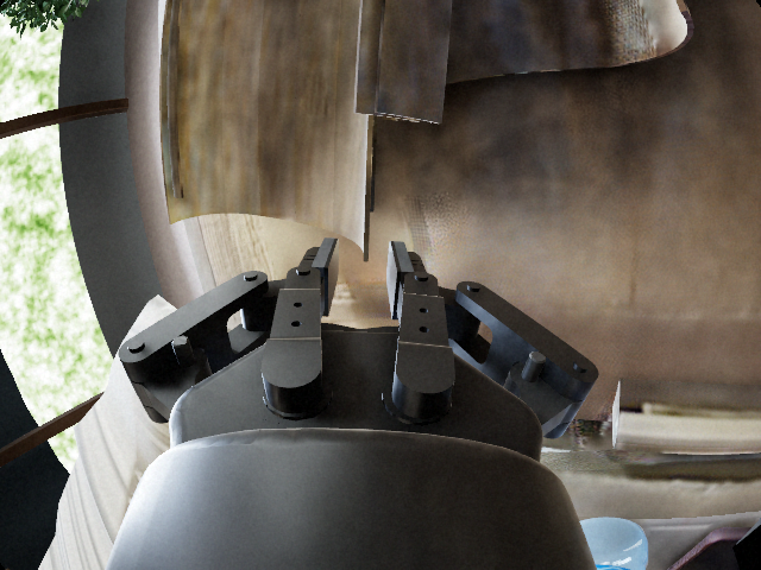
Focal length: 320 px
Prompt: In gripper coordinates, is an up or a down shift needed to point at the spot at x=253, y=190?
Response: up

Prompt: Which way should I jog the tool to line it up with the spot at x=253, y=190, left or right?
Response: left

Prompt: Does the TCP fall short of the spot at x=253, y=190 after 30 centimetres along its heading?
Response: no

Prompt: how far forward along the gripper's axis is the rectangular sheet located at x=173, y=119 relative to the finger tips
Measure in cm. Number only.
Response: 9.6

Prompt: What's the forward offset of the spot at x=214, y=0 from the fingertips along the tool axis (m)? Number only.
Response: 0.126

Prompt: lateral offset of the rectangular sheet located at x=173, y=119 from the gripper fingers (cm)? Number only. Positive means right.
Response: -15.1

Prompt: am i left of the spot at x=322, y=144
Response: no

